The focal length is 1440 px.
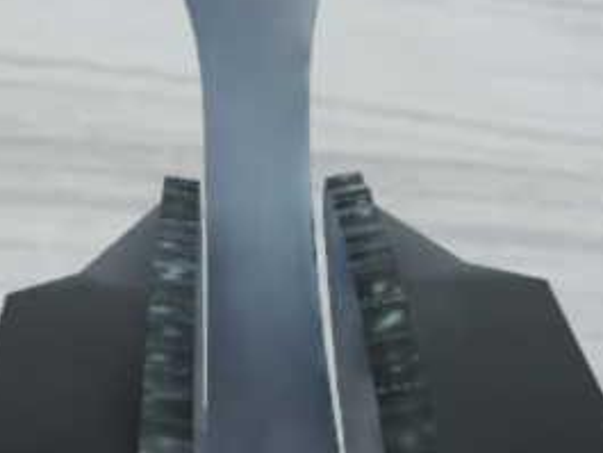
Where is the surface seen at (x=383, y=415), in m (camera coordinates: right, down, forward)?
(0.005, 0.012, 0.088)

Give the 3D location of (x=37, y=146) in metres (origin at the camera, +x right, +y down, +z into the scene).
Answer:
(-0.054, -0.016, 0.292)

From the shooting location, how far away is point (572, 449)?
0.277 feet

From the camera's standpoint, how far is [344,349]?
11.3 centimetres

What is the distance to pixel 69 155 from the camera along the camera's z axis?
29.2cm

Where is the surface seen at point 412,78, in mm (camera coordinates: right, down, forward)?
(22, -30, 297)

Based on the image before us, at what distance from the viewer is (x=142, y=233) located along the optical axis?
0.123 meters

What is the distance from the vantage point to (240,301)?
0.438 feet

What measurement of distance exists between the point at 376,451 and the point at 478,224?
0.679 feet

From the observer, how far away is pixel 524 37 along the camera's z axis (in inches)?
11.79

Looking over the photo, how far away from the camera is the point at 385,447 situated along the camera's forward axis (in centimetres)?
8.6

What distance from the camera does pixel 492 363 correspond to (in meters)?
0.094

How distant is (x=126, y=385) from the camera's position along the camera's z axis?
0.299 ft
